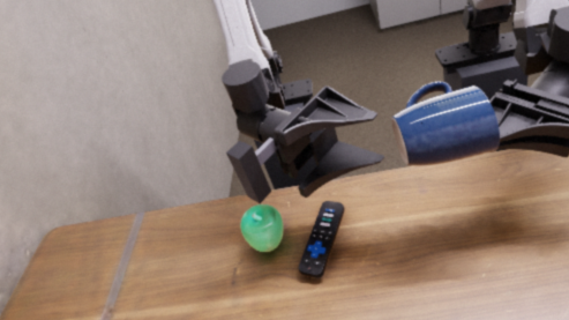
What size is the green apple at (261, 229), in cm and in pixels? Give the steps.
Real span ≈ 7.5 cm
Edge pixels: (261, 204), (261, 251)
Span in pixels = 251 − 204 = 47 px
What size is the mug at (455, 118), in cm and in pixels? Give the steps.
Real span ≈ 12.1 cm
Edge pixels: (393, 134), (492, 109)
Span in pixels = √((492 − 393)² + (134 − 109)²) = 102 px
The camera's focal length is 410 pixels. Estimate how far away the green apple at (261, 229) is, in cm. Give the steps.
Distance from the camera = focal length × real span ÷ span in pixels = 410 × 7.5 ÷ 47 = 65.4 cm
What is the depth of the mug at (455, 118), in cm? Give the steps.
Distance from the camera = focal length × real span ÷ span in pixels = 410 × 12.1 ÷ 102 = 48.6 cm
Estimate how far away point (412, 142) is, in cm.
48.8
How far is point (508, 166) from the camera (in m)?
0.702
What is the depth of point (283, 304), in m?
0.624
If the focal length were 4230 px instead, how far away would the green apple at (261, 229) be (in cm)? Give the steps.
Distance from the camera = focal length × real span ÷ span in pixels = 4230 × 7.5 ÷ 47 = 675.0 cm
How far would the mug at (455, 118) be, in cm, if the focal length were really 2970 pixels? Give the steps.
Distance from the camera = focal length × real span ÷ span in pixels = 2970 × 12.1 ÷ 102 = 352.3 cm
